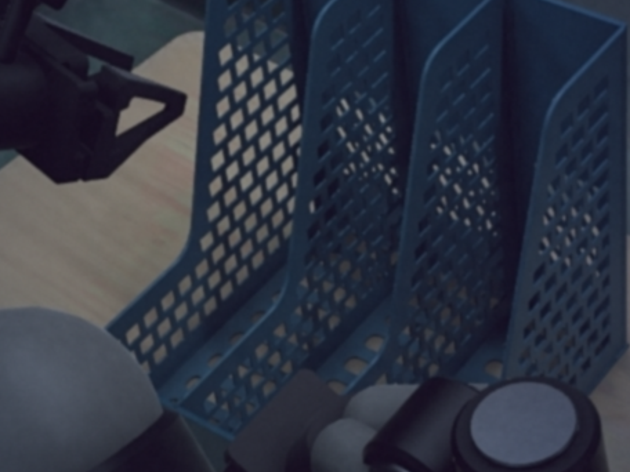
Along the camera's viewing axis, the spot at pixel (105, 158) is 43 inches out.
Along the camera's viewing axis, the spot at pixel (567, 464) is 30 inches out.
Along the camera's viewing axis, the spot at pixel (583, 258) is 45 inches out.
